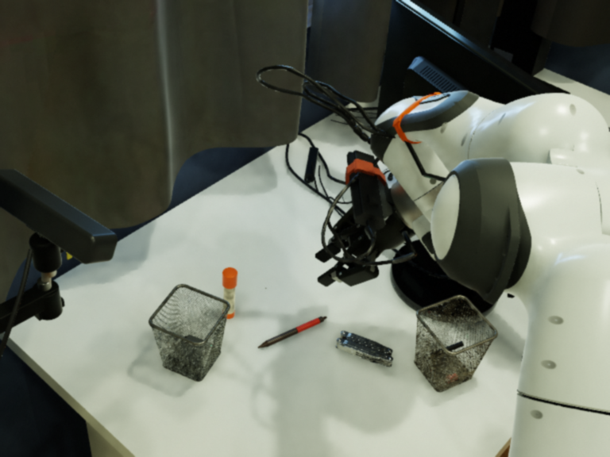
Of the mesh pen holder near 433,366 and the point at 296,126, the camera is closer to the mesh pen holder near 433,366.
Comparing how far the point at 590,78 and the mesh bin near 187,359 are from the camera, the nearer is the mesh bin near 187,359.
From the viewpoint of this photo, the point at 350,332 is one hundred thirty-three centimetres away.
The mesh pen holder near 433,366 and the point at 590,78 sit about one hundred eleven centimetres from each other.
Along the camera's viewing axis, the point at 375,9 is one hundred fifty centimetres out.
As the crow flies, the point at 185,374 to the mesh bin near 187,359 is two centimetres.
